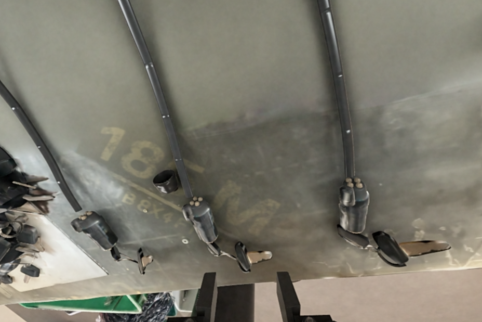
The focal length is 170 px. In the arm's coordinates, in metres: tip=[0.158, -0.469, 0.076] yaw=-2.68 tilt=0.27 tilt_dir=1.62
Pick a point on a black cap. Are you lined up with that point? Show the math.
Black cap: at (166, 186)
Spot straight below the gripper: (251, 203)
Gap right in the picture ≈ -0.073 m
Gap up in the picture ≈ 0.028 m
Picture right, in the arm's axes = (cos(yaw), sin(yaw)) = (cos(-2.68), sin(-2.68)) = (-0.895, -0.445)
Picture up, in the arm's axes = (-sin(yaw), cos(yaw)) = (0.445, -0.895)
Move = gap right × picture right + gap up × picture up = -0.073 × (-0.895, -0.445) + 0.028 × (0.445, -0.895) = (0.078, 0.007) m
New position = tip + move = (0.158, -0.469) + (0.078, 0.007) = (0.236, -0.462) m
Length of the move = √(0.078² + 0.007²) = 0.078 m
Lined up (within 0.02 m)? 0.078 ≥ 0.02, so no
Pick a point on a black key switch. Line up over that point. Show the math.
Black key switch: at (357, 191)
Spot straight below the gripper: (251, 203)
Gap right in the picture ≈ 0.079 m
Gap up in the picture ≈ 0.037 m
Picture right, in the arm's axes = (cos(yaw), sin(yaw)) = (cos(-2.68), sin(-2.68)) = (-0.895, -0.445)
Picture up, in the arm's axes = (-sin(yaw), cos(yaw)) = (0.445, -0.895)
Move = gap right × picture right + gap up × picture up = 0.079 × (-0.895, -0.445) + 0.037 × (0.445, -0.895) = (-0.054, -0.068) m
New position = tip + move = (0.158, -0.469) + (-0.054, -0.068) = (0.104, -0.537) m
Length of the move = √((-0.054)² + (-0.068)²) = 0.087 m
Lined up already (within 0.02 m)? 0.087 ≥ 0.02, so no
